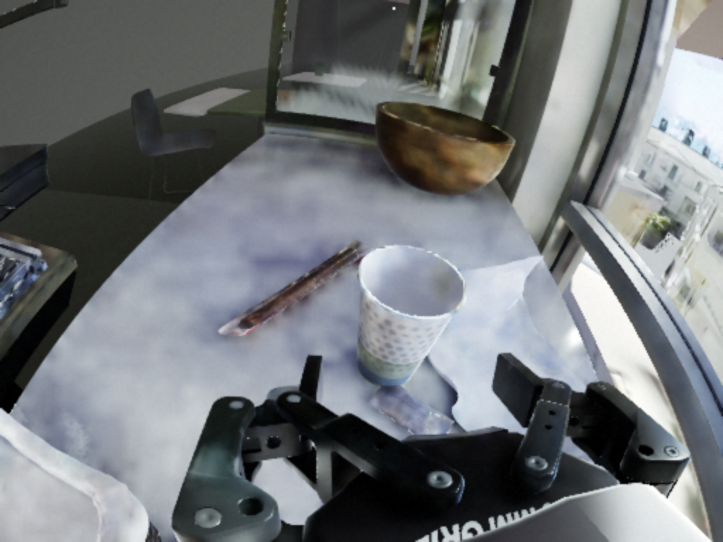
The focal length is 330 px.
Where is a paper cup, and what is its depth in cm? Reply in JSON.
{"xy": [401, 335], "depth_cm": 24.3}
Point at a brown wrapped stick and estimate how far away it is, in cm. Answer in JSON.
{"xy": [295, 287], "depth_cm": 37.9}
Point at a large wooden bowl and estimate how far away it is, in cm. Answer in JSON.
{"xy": [420, 157], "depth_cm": 57.9}
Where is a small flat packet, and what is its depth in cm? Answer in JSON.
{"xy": [408, 405], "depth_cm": 28.5}
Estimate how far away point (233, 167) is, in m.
0.661
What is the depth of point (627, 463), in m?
0.064
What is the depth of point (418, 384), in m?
0.314
